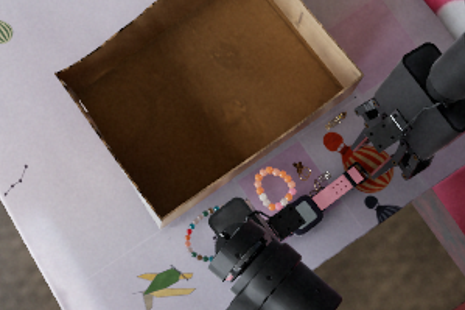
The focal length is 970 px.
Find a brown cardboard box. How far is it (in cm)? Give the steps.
Position in the image: (229, 52)
Edges: (108, 150), (307, 9)
Size in pixels = sqrt((307 - 108)**2 + (150 - 9)**2) = 244 px
Actual size ~ 31.5 cm
Distance = focal length * actual size / size in pixels = 970 * 31.5 / 244 = 125.2 cm
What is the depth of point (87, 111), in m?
1.291
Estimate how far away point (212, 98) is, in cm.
127.9
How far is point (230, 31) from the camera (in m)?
1.297
